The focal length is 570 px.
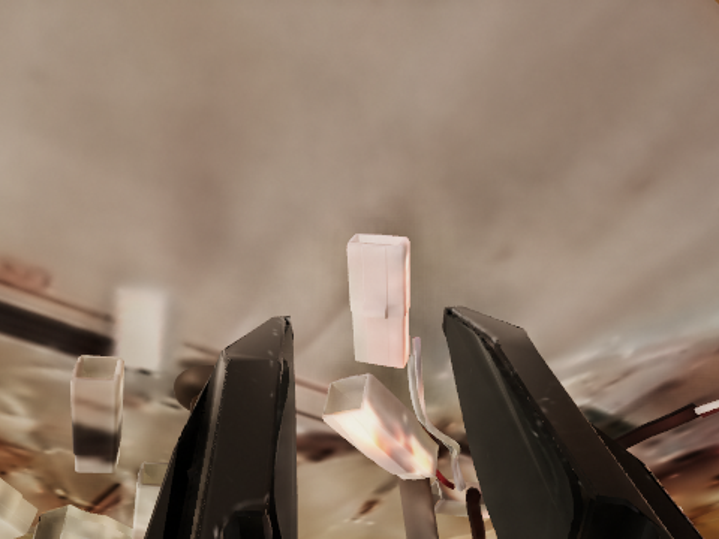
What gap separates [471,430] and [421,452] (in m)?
0.05

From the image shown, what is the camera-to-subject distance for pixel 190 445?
67mm

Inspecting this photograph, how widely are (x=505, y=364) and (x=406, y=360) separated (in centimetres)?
3.9

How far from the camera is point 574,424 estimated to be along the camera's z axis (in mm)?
63

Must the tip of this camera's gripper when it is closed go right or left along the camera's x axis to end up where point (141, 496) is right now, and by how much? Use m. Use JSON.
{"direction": "left", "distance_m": 0.050}

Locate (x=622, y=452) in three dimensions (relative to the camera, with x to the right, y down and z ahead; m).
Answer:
(0.031, 0.022, 0.070)

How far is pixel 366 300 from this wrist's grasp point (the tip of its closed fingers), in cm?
0.5

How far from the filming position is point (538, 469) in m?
0.06

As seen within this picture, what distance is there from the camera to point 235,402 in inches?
2.58

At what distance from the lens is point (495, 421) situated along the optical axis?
0.08 m

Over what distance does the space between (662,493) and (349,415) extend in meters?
0.07

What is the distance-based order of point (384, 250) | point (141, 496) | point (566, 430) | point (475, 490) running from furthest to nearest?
point (475, 490) > point (141, 496) > point (384, 250) > point (566, 430)

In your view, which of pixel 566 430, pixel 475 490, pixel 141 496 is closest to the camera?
pixel 566 430

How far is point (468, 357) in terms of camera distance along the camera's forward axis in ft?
0.30

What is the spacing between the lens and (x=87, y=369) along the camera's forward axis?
0.10m

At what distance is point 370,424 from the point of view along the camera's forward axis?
0.12m

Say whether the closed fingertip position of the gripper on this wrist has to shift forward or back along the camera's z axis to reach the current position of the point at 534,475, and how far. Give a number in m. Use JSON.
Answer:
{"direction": "back", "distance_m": 0.040}

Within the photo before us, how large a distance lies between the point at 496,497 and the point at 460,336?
1.01 inches

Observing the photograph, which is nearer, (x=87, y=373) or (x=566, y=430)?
(x=566, y=430)

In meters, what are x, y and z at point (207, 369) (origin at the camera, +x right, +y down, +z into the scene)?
(-0.035, 0.023, 0.127)

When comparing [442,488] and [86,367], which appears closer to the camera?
[86,367]

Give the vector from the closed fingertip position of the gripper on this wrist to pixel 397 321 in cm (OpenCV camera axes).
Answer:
(0.6, -0.1, -0.2)

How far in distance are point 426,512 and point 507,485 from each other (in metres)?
0.07

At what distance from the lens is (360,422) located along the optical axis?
4.80 inches

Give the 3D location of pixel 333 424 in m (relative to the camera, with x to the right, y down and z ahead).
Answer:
(-0.006, 0.034, 0.125)

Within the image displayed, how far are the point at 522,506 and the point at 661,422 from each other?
9.8cm

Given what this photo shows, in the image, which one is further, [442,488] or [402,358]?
[442,488]
